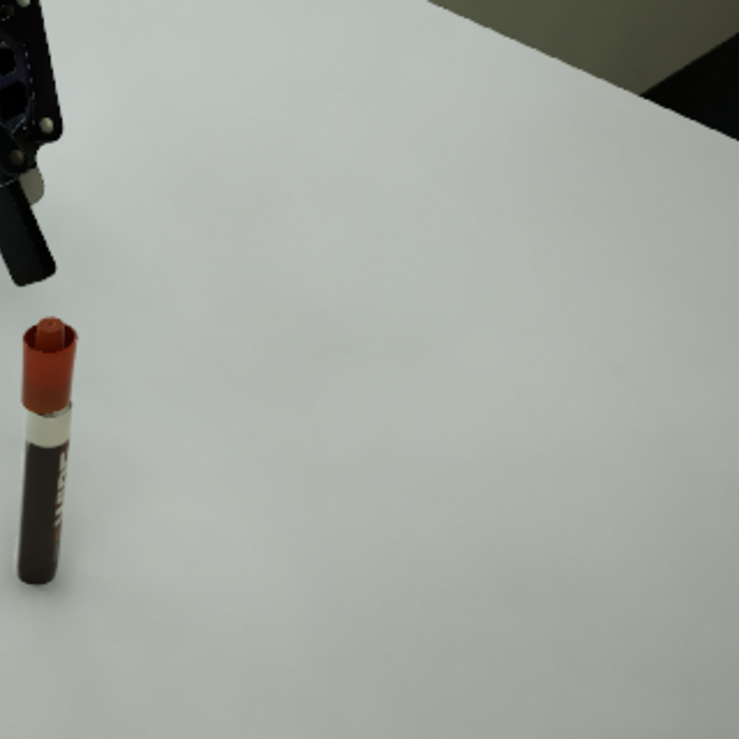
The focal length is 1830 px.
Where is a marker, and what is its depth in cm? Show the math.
Location: (51, 469)
Endpoints: (18, 490), (64, 494)
Size in the image = √((64 - 18)² + (494 - 490)²) = 46 px
Physical size ≈ 1.7 cm
Distance from the camera = focal length × physical size / size in the image = 1830 × 1.7 / 46 = 67.6 cm
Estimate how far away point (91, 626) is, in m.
0.692
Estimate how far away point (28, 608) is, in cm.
69.6
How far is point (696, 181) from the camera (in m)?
0.984
